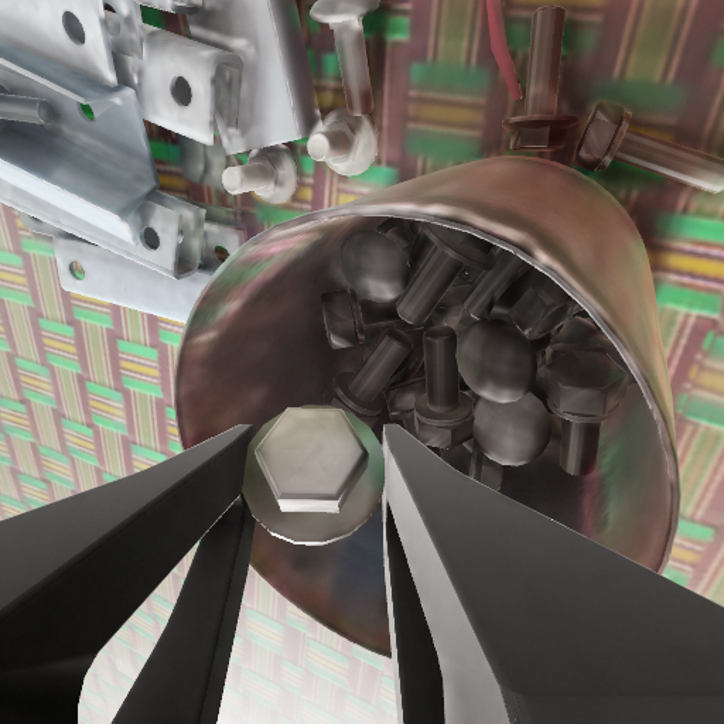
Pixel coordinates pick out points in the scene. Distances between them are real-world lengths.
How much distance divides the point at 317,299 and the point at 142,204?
0.10 metres

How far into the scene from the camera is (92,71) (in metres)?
0.20

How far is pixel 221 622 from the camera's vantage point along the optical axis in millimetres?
79

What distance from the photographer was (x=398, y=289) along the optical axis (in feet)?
0.54

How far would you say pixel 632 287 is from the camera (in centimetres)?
11.7

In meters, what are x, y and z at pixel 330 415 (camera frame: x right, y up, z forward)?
(-0.005, -0.009, 0.088)

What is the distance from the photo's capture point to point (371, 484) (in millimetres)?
89

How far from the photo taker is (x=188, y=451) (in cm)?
7.7

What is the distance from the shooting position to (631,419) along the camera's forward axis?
0.16 metres

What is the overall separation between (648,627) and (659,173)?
18.1 centimetres

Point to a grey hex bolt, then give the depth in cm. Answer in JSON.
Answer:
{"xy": [293, 488], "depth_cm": 8.1}

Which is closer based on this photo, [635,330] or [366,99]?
[635,330]

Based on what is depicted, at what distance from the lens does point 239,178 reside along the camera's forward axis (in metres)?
0.21

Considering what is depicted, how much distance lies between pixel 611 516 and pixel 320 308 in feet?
0.36

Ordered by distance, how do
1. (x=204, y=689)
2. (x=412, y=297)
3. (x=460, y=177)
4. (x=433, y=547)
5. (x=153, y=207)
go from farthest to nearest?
(x=153, y=207) > (x=412, y=297) > (x=460, y=177) > (x=204, y=689) > (x=433, y=547)

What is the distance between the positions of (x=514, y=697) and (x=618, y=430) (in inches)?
6.36

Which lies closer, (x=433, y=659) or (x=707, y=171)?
(x=433, y=659)

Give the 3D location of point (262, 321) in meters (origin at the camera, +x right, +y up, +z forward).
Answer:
(-0.029, 0.012, 0.154)
